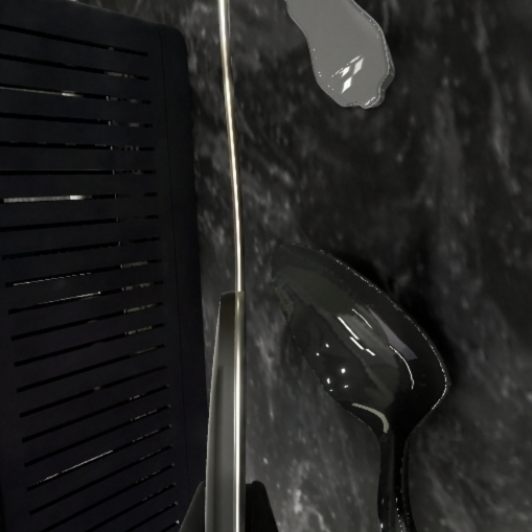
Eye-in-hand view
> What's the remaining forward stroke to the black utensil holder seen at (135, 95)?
Close to 16.9 cm.
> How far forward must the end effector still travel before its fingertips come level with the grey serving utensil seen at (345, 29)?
Something like 12.3 cm.
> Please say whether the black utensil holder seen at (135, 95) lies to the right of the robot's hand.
no
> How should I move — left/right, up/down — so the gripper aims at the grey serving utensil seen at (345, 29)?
The move is 3.4 cm to the right and 9.2 cm up.
